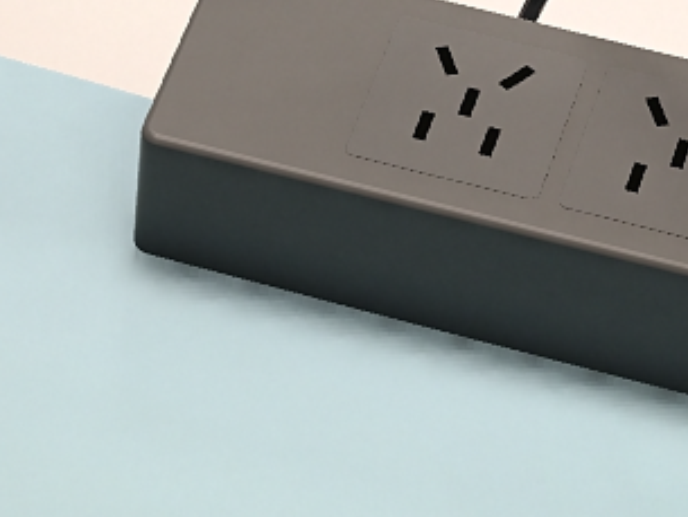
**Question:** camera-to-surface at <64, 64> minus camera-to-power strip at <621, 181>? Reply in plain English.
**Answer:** Approximately 0.440 m.

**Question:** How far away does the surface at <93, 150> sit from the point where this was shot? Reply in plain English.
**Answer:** Looks like 1.158 m.

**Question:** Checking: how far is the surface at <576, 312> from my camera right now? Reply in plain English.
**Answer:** The camera is 1.120 m from the surface at <576, 312>.

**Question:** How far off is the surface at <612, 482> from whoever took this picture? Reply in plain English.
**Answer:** About 1.110 m.

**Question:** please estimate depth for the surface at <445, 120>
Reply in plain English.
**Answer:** About 1.128 m from the camera.

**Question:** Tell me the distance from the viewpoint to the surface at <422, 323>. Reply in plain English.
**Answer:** Looks like 1.133 m.

